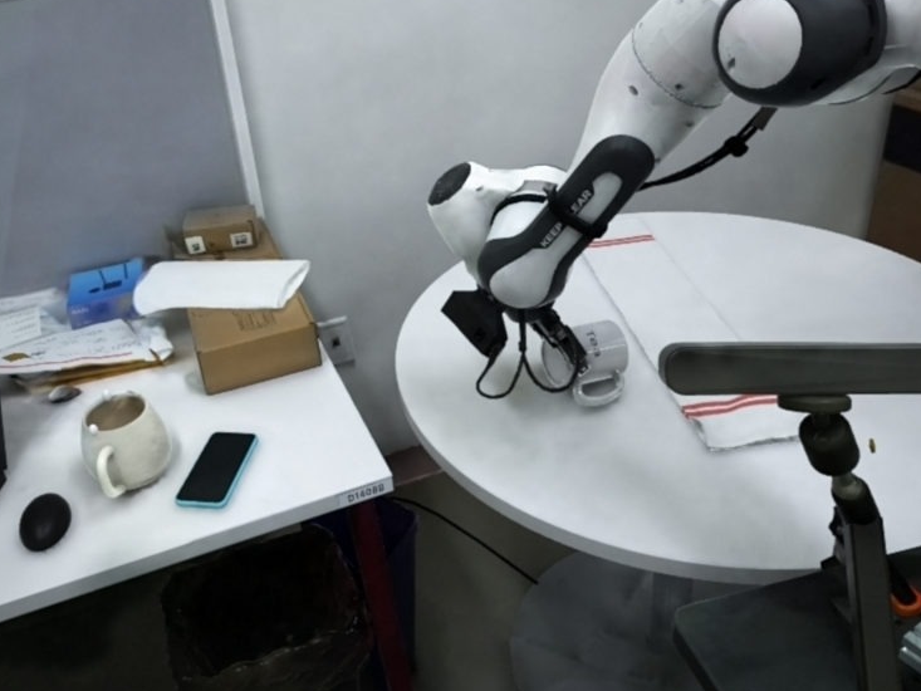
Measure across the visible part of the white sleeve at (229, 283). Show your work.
Real size ≈ 28.6 cm
Opposite edges: (133, 289), (302, 280)
Apparent size = √((302 - 133)² + (289 - 280)²) = 169 px
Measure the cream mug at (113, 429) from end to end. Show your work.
Real size ≈ 13.2 cm
Opposite edges: (93, 402), (152, 480)
Apparent size = √((152 - 93)² + (480 - 402)²) = 98 px
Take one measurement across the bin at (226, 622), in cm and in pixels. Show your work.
Real size ≈ 31.1 cm
Opposite edges: (172, 675), (374, 636)
Apparent size = √((374 - 172)² + (675 - 636)²) = 206 px
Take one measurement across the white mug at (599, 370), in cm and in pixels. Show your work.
Real size ≈ 11.8 cm
Opposite edges: (597, 321), (602, 404)
Apparent size = √((602 - 597)² + (404 - 321)²) = 83 px
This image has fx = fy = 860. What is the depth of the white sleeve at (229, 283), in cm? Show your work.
Depth = focal length × real size / apparent size = 860 × 28.6 / 169 = 145.5 cm
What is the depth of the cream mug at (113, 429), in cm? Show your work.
Depth = focal length × real size / apparent size = 860 × 13.2 / 98 = 115.8 cm
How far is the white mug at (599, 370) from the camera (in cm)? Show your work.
Depth = focal length × real size / apparent size = 860 × 11.8 / 83 = 122.3 cm
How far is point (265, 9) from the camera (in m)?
1.569
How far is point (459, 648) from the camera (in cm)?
173.0
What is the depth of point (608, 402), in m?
1.189
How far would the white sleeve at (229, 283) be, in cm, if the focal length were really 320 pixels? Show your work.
Depth = focal length × real size / apparent size = 320 × 28.6 / 169 = 54.2 cm
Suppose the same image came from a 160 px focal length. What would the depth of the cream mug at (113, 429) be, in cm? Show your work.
Depth = focal length × real size / apparent size = 160 × 13.2 / 98 = 21.6 cm
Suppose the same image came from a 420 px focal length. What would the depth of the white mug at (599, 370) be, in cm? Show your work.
Depth = focal length × real size / apparent size = 420 × 11.8 / 83 = 59.7 cm
